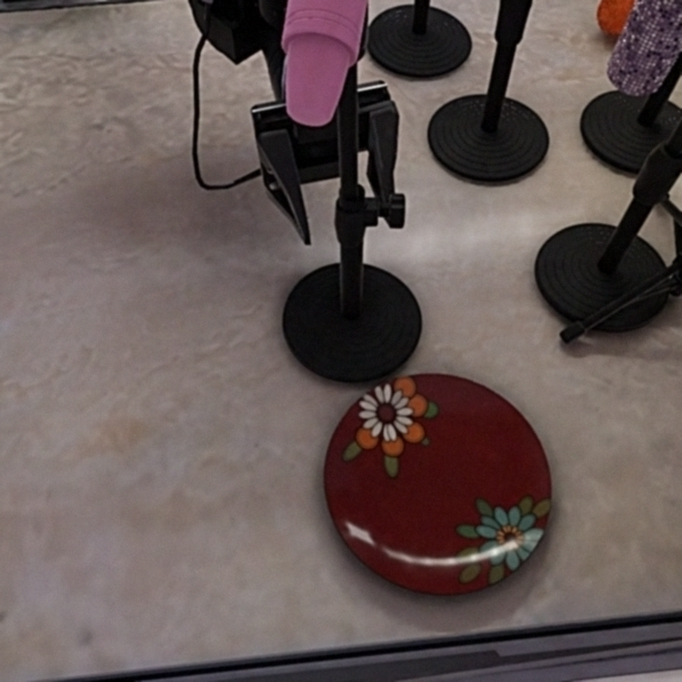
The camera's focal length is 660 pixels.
Prompt: the depth at the pink microphone at <325, 65>?
a) 13.4 centimetres
b) 24.0 centimetres
Response: b

Prompt: For this image, determine the depth of the black tripod stand at <652, 287>.
a) 50.9 centimetres
b) 25.9 centimetres
Response: a

Prompt: Find the distance between the black tripod stand at <652, 287> and the pink microphone at <325, 65>.
a) 37.0 centimetres
b) 18.6 centimetres
c) 73.6 centimetres
d) 146.7 centimetres
Response: a

Prompt: Which is the more faraway one, the dark red round plate at <408, 457> or point <107, 296>?
a) point <107, 296>
b) the dark red round plate at <408, 457>
Response: a

Prompt: Point <434, 265> and point <606, 492>: which is further from the camera?
a) point <434, 265>
b) point <606, 492>
Response: a

